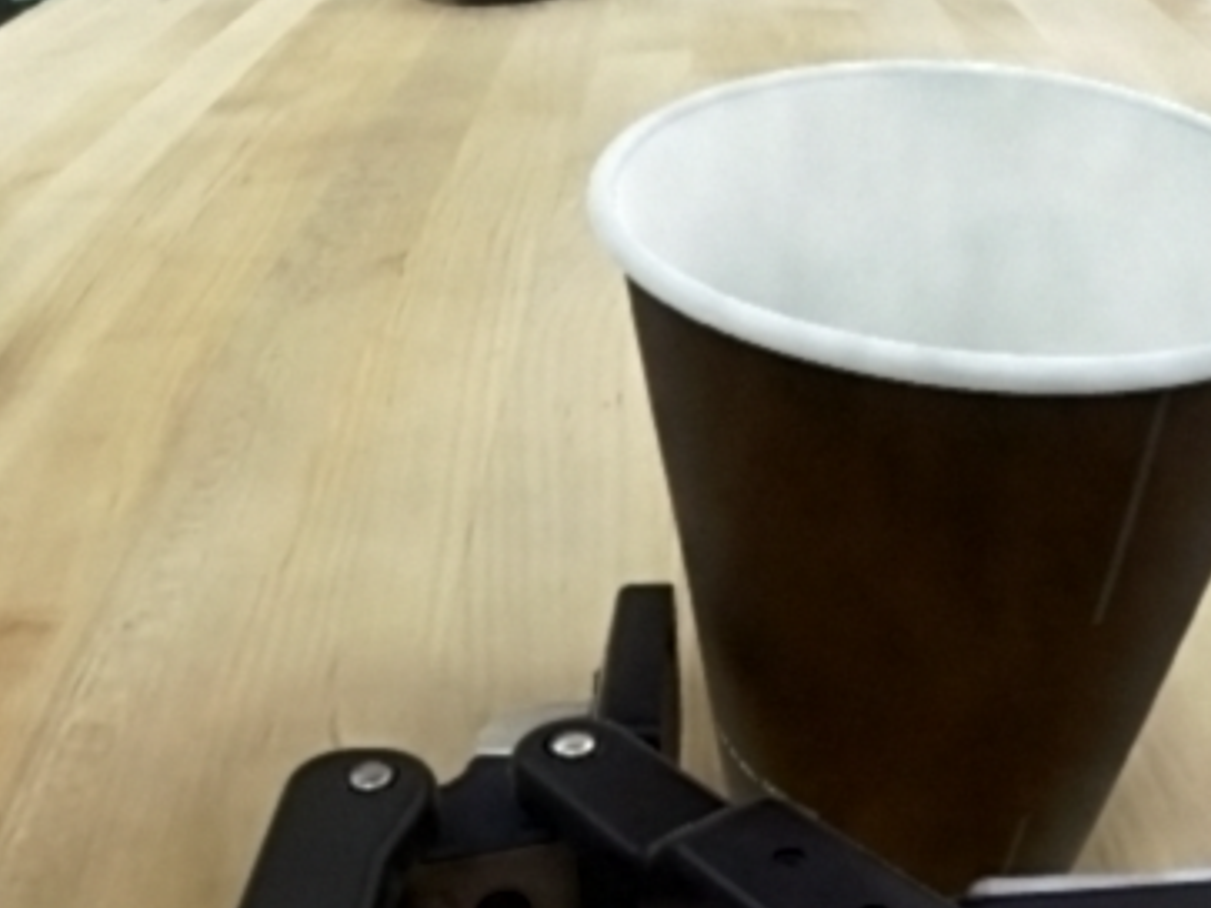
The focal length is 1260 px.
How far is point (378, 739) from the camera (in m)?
0.212
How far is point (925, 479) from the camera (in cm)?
11.9
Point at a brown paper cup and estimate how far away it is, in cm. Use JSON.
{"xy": [999, 535], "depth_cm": 12.2}
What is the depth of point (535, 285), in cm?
35.4
